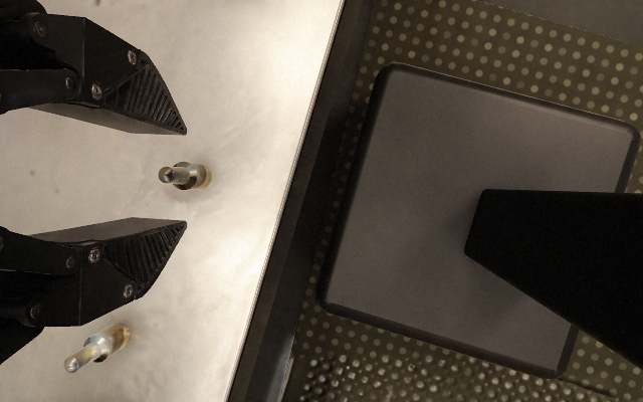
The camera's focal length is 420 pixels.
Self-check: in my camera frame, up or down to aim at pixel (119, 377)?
Down
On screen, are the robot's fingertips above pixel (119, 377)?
Yep
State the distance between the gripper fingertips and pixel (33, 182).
0.11m
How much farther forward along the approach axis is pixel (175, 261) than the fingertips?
0.05m
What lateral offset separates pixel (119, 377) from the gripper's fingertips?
Left 0.05m
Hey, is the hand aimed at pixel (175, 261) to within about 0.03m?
Nope
